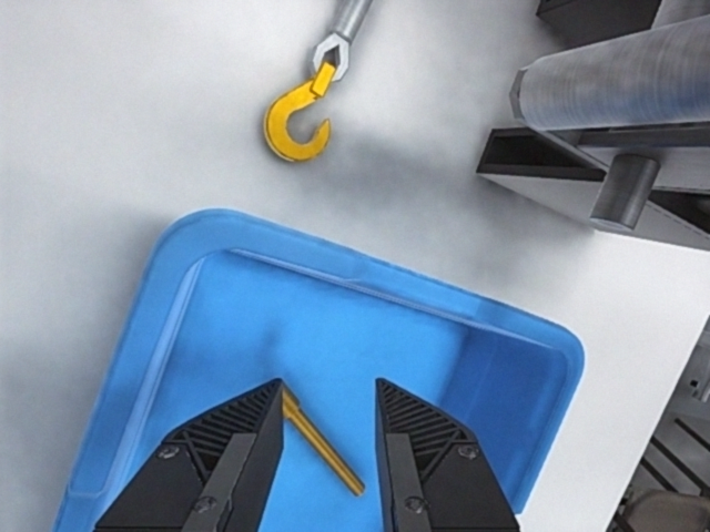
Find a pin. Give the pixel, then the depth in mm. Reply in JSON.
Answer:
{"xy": [303, 426], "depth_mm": 262}

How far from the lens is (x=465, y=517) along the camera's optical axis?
0.09 metres

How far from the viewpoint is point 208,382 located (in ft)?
0.81

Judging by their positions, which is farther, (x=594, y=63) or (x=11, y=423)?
(x=11, y=423)

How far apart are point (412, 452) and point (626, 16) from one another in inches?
10.44

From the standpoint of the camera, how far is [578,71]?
4.90 inches

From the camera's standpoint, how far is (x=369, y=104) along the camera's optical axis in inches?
9.67

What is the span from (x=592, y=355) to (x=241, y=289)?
30.6cm

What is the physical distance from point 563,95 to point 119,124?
0.618 feet

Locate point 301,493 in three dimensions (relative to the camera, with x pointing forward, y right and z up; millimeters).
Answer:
(289, -36, -152)

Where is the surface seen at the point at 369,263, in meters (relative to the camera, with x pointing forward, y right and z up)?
(0.193, 0.007, 0.001)

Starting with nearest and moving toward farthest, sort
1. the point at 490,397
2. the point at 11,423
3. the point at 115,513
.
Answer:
the point at 115,513 < the point at 11,423 < the point at 490,397

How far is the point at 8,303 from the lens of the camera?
203 mm

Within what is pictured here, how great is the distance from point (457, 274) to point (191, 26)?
21.2 centimetres

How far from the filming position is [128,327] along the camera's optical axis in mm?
152

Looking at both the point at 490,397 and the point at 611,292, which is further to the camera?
the point at 611,292

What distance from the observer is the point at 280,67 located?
223 mm

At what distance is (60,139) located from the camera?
196 mm
